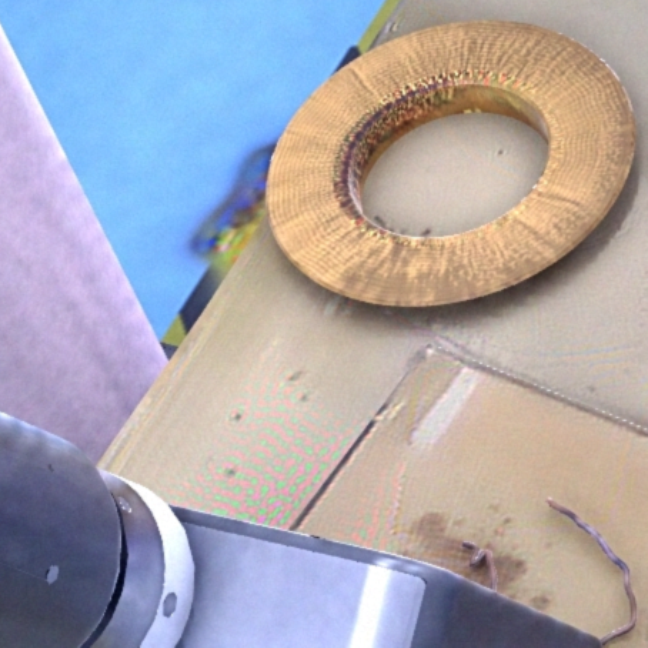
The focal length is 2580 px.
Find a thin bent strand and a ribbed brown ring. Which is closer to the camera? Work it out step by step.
Thin bent strand: pixel (617, 633), depth ≈ 78.6 cm
Ribbed brown ring: pixel (531, 239), depth ≈ 88.2 cm
Comparison: 78.6 < 88.2
Answer: thin bent strand
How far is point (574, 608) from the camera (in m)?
0.800
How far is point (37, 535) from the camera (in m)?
0.463
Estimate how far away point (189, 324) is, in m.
2.024
